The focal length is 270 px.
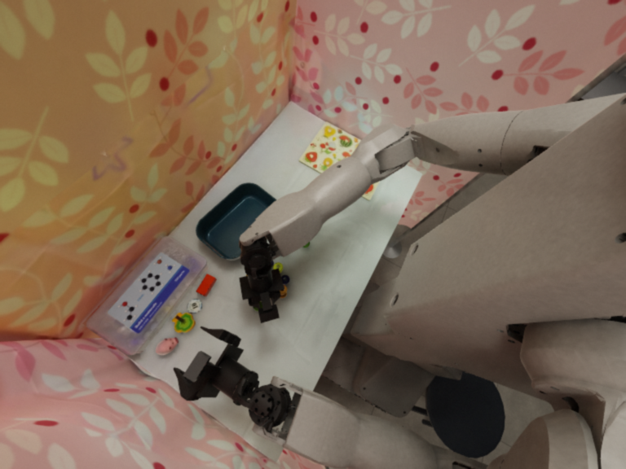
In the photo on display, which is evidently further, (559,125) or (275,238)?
(275,238)

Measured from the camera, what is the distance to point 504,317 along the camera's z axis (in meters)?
0.299

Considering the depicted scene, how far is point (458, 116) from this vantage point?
55.0 centimetres

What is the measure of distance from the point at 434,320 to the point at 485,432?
958 millimetres

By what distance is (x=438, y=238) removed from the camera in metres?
0.468

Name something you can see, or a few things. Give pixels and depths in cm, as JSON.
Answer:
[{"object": "fruit puzzle board", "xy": [314, 146], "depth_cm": 100.9}, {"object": "clear plastic kit box", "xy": [145, 305], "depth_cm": 68.9}]

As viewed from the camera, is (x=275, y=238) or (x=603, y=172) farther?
(x=275, y=238)

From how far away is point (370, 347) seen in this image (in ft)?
3.935

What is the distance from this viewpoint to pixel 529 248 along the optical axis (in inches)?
9.79

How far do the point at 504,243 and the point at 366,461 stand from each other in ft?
1.423

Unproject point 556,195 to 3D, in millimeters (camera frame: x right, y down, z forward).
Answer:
(229, -37, 252)

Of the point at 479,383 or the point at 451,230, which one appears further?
the point at 479,383

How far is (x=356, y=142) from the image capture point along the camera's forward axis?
1045 mm

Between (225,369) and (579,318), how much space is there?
0.528 meters

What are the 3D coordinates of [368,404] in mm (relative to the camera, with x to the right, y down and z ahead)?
(283, 874, 1378)

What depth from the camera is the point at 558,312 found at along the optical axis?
243 mm

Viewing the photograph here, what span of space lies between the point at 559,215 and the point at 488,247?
8.4 centimetres

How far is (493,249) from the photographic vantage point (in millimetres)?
301
